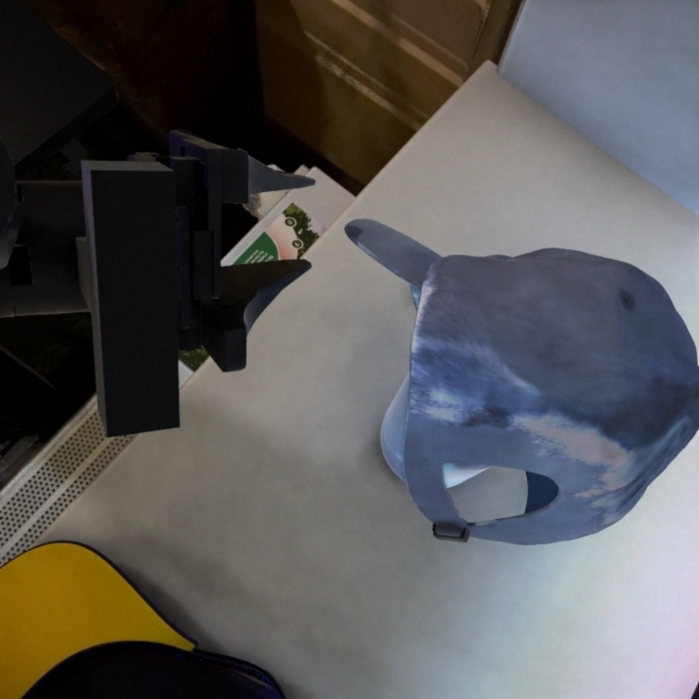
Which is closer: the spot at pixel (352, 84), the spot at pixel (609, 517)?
the spot at pixel (609, 517)
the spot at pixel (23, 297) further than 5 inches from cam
yes
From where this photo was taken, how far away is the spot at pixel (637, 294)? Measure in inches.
12.2 inches
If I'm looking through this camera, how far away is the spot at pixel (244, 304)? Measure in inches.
13.0 inches
